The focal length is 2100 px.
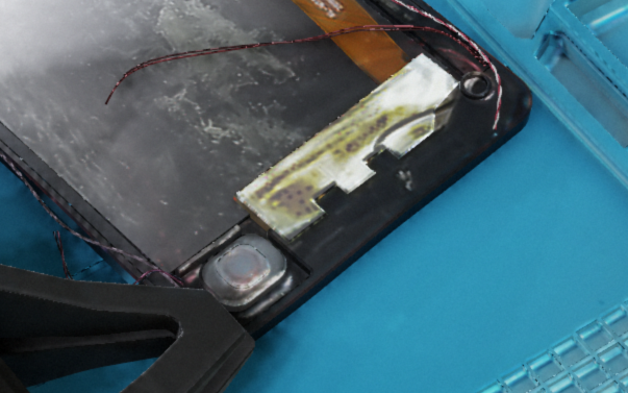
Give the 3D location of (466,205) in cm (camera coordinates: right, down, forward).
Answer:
(3.8, 0.2, 52.9)

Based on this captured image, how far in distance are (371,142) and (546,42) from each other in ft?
0.199

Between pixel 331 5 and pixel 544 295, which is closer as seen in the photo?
pixel 544 295

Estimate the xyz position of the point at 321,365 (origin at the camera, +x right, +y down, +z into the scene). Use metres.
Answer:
(0.002, 0.040, 0.498)

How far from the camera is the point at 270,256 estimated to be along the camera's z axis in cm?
50.8

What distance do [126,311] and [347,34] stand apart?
147 mm

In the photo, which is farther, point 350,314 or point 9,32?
point 9,32

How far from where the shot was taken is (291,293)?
1.649 feet

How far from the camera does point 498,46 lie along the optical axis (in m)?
0.557

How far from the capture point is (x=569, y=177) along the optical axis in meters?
0.536

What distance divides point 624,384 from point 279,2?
140 mm

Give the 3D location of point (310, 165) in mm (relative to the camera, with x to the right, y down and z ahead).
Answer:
(-1, -8, 525)

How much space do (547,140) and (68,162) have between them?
0.404 ft

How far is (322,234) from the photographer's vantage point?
514 mm

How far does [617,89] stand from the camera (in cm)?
54.8

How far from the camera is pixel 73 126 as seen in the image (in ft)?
1.741

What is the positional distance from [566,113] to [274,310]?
0.325 ft

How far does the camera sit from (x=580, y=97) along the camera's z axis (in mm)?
552

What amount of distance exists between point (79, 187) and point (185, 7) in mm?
65

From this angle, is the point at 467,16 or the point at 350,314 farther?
the point at 467,16

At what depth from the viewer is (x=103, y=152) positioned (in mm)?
526
